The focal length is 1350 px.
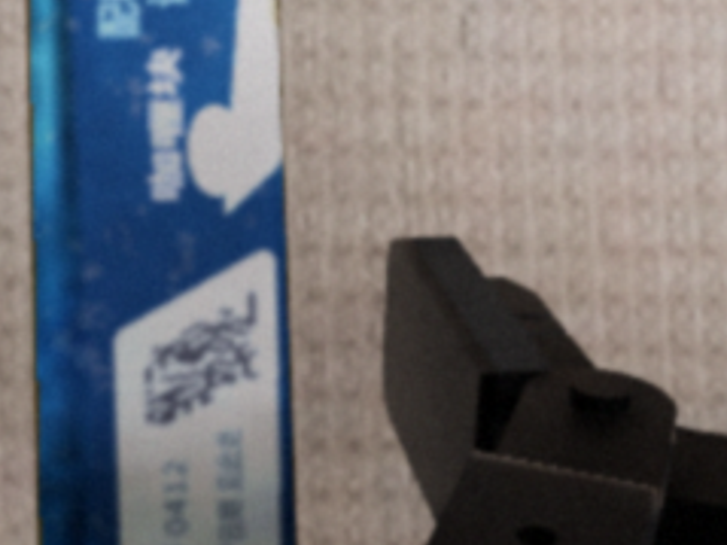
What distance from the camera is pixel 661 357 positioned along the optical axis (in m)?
0.332

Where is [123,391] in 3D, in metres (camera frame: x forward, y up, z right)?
(0.120, -0.011, -0.022)

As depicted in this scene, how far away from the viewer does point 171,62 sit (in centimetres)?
12.2

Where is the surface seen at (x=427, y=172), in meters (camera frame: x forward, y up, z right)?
(0.324, 0.024, 0.014)

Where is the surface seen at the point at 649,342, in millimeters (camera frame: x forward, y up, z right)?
(332, -16, 65)

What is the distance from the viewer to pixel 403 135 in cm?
32.3

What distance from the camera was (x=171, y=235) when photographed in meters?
0.122

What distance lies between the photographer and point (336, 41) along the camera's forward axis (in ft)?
1.055

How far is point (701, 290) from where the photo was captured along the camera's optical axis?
0.335 metres

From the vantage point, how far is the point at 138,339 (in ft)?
0.396

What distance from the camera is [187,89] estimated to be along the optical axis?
122 mm

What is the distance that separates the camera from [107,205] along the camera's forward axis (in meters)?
0.121
